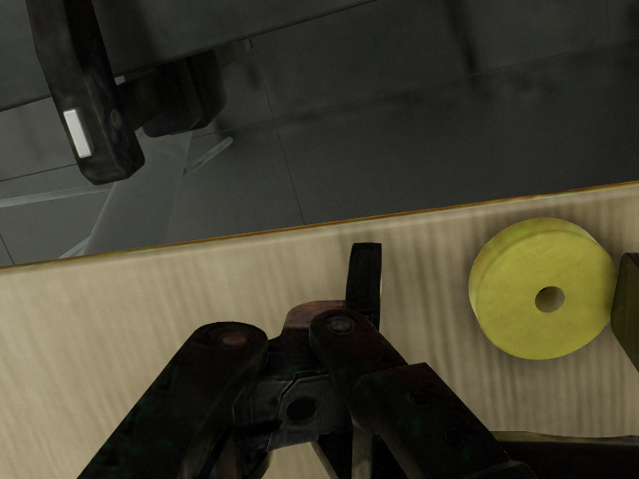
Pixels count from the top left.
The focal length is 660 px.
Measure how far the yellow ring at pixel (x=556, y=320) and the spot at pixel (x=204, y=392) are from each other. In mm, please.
roughly 100 millimeters
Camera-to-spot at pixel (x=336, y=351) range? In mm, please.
roughly 112 millimeters
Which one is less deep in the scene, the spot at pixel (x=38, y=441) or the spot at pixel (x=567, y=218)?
the spot at pixel (x=567, y=218)
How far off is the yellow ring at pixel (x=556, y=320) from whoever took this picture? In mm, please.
roughly 165 millimeters
